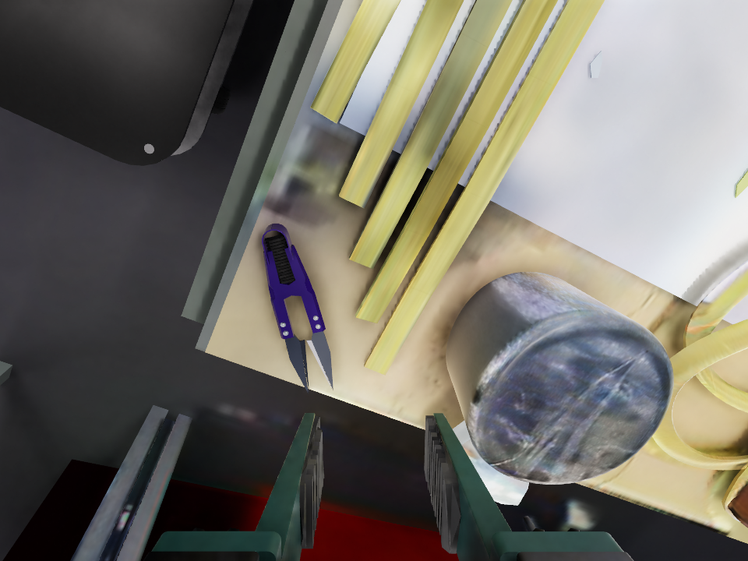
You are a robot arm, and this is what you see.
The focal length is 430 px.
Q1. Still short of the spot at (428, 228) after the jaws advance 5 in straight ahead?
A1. No.

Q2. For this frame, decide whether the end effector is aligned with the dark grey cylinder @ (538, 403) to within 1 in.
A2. No.

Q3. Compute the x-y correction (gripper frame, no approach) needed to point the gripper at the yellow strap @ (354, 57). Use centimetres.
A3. It's 0.8 cm left and 16.3 cm up.

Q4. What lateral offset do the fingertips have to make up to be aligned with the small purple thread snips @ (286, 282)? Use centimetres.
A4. That's 4.5 cm left.

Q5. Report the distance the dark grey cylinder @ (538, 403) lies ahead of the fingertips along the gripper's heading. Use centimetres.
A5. About 3.6 cm.

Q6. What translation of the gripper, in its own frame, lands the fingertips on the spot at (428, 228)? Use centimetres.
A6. You'd move 3.1 cm right, 8.4 cm up and 6.9 cm forward.

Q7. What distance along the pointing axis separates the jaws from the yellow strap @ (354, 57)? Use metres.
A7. Something like 0.047 m.

